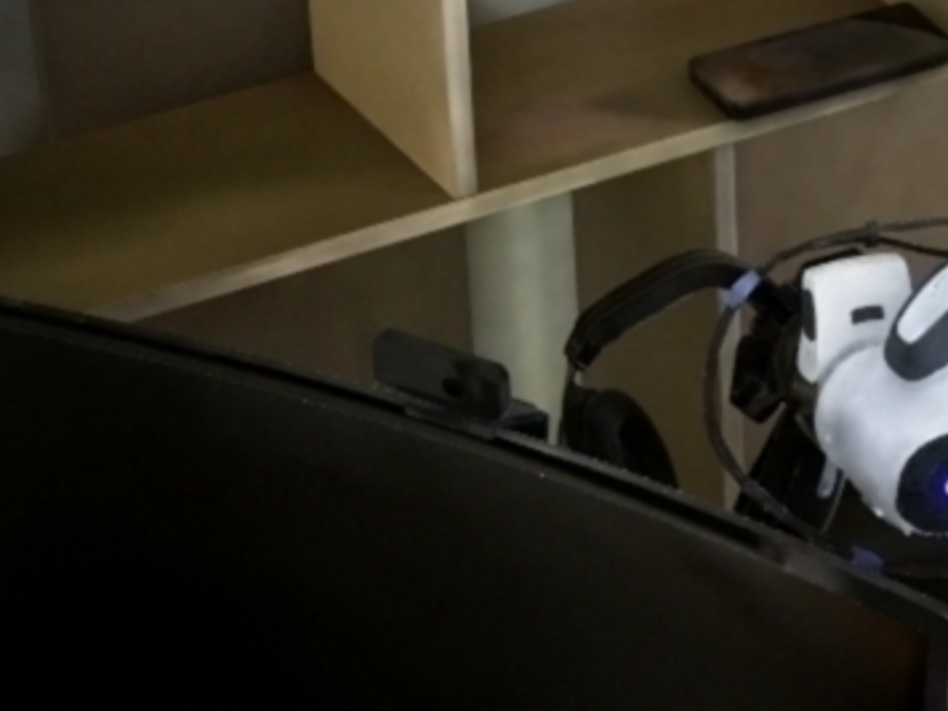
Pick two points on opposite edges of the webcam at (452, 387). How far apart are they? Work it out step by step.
Physical size ~ 11.3 cm
Opposite edges: (370, 360), (548, 420)
Size in the image = sqrt((548 - 370)**2 + (420 - 360)**2) = 188 px
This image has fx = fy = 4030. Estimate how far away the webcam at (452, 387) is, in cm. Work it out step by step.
Depth = focal length * physical size / size in the image = 4030 * 11.3 / 188 = 242.2 cm
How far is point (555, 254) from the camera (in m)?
3.103
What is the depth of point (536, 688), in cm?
238.1
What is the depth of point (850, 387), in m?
2.449
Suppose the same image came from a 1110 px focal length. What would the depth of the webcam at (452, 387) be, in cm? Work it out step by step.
Depth = focal length * physical size / size in the image = 1110 * 11.3 / 188 = 66.7 cm
